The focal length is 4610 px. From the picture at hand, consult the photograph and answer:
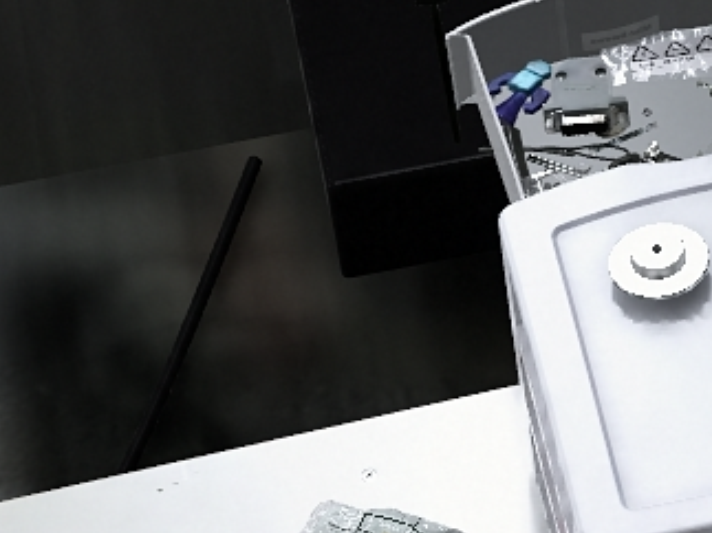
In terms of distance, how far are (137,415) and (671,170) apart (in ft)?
4.025

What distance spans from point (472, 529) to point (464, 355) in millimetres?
1083

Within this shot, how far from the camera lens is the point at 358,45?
3190 mm

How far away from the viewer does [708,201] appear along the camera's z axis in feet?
6.581

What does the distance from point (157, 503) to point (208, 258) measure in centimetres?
113.9

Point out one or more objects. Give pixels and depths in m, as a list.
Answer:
- blue gadget [532,73]: 2.133 m
- metal pulley [655,274]: 1.962 m

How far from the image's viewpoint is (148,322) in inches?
128.01

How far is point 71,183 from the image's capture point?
3.343 metres

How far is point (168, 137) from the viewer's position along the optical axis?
3361 millimetres

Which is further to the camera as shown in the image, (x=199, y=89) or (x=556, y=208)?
(x=199, y=89)

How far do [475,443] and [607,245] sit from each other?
0.618ft

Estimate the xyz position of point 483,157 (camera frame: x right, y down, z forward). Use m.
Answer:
(0.086, -0.074, 3.112)

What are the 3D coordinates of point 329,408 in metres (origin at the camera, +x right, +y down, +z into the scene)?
(-0.018, 0.098, 3.184)

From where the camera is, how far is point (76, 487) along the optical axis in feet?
7.090

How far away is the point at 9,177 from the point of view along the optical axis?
335.4 centimetres

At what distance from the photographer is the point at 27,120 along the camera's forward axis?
3388mm

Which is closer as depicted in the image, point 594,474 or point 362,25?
point 594,474
